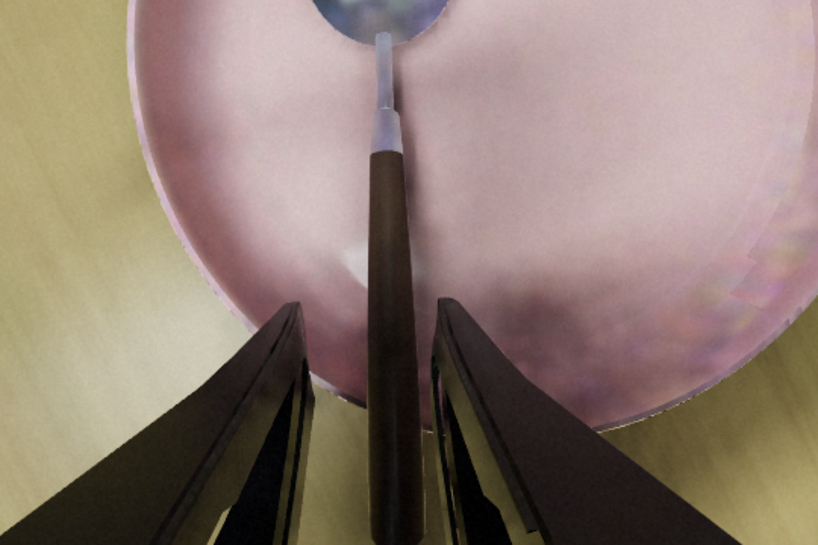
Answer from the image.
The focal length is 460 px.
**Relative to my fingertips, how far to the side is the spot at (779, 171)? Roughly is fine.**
right 13 centimetres

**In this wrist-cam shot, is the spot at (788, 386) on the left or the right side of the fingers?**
right

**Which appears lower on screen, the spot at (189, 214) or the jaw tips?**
the jaw tips

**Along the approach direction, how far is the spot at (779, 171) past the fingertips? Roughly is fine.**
5 centimetres

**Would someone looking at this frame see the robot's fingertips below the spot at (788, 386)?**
no

